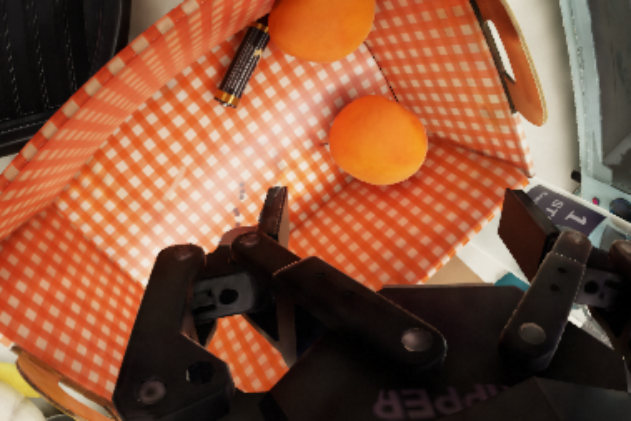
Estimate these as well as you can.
hand-frame displacement to the small battery (millimetres; count left and up and forward as positive): (72, 45, 69)
measured fingertip distance to the orange fruit located at (390, 153) (millimetres): 60
gripper lateral delta to pixel (64, 49) (millimetres; count left as positive): 171
Vertical TCP aim correction toward pixel (64, 49) (wrist cam): up
pixel (64, 49) forward offset from the jaw tips along the gripper's pointing direction (millimetres): 50
